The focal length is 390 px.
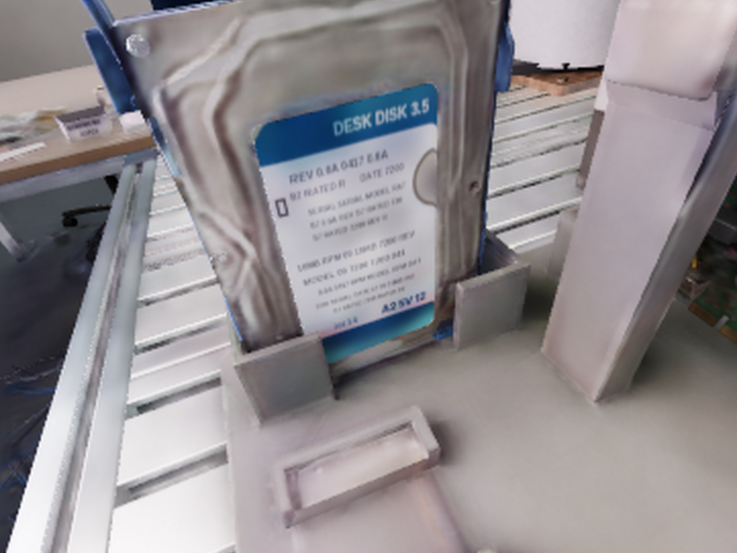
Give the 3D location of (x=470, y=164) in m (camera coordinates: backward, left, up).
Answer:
(-0.139, -0.035, 0.041)

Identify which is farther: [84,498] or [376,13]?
[84,498]

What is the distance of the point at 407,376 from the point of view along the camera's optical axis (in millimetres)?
181

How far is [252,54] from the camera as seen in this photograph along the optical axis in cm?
8.9

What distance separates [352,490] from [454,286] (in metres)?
0.088

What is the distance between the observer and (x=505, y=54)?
11.9 centimetres

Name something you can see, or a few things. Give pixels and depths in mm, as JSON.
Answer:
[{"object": "hard drive", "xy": [352, 154], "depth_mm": 116}]

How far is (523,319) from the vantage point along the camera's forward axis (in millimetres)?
201

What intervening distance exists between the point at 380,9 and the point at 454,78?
0.103 ft

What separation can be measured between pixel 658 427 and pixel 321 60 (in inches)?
6.85

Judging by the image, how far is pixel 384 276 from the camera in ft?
0.499

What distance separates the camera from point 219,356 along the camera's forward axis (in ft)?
0.682

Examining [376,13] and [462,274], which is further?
[462,274]

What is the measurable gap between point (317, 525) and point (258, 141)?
0.420ft

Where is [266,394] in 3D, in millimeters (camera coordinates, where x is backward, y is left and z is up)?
(-158, 42, -46)

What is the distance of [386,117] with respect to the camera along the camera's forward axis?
11.3 cm

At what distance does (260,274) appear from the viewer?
0.130m

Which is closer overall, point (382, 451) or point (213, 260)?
point (213, 260)
